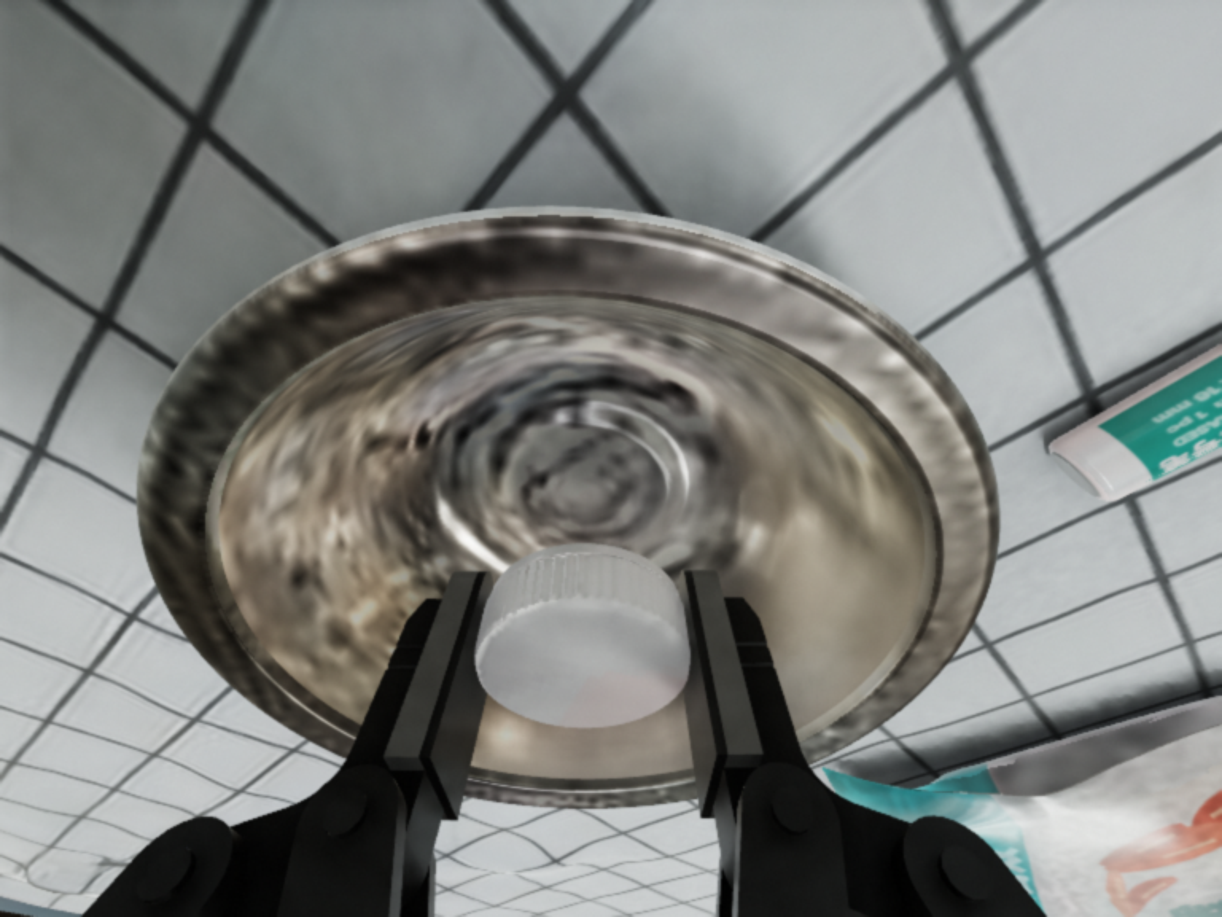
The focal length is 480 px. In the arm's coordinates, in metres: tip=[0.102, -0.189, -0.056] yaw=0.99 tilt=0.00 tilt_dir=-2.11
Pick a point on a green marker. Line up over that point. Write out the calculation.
Green marker: pixel (1178, 411)
Where the gripper would land: (591, 526)
Offset right in the picture ~ 0.117 m
Offset up in the picture ~ 0.039 m
Picture right, in the arm's axes = (cos(yaw), sin(yaw)) = (cos(0.99), sin(0.99)) = (0.549, 0.836)
Picture up, in the arm's axes = (-sin(yaw), cos(yaw)) = (-0.836, 0.549)
Move = offset right * picture right + offset up * picture up = 0.117 * (0.549, 0.836) + 0.039 * (-0.836, 0.549) = (0.032, 0.119) m
Target = tip + move = (0.102, -0.189) + (0.032, 0.119) = (0.134, -0.070) m
Length of the move = sqrt(0.032**2 + 0.119**2) = 0.123 m
Lined up already (within 0.02 m)? 0.123 >= 0.02, so no
